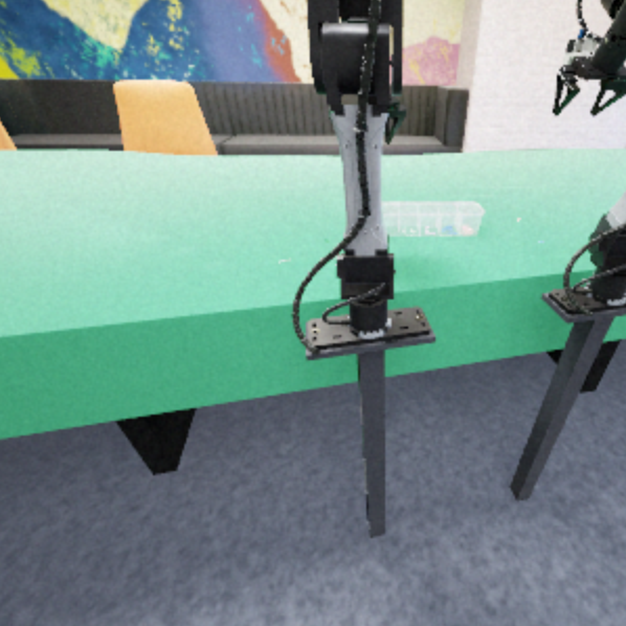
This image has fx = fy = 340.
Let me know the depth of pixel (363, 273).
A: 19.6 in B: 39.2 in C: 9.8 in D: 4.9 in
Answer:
A
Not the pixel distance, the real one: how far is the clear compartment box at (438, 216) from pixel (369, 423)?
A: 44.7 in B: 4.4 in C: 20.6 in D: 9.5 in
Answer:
C
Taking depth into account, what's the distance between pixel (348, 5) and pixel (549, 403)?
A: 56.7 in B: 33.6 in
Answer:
B
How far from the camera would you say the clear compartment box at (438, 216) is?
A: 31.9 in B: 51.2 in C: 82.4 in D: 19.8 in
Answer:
A
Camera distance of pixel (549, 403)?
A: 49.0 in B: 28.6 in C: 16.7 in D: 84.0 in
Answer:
B
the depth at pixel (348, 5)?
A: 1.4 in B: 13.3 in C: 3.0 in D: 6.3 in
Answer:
B
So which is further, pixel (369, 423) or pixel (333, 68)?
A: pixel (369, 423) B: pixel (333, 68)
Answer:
A
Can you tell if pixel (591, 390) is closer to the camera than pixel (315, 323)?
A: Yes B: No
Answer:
B
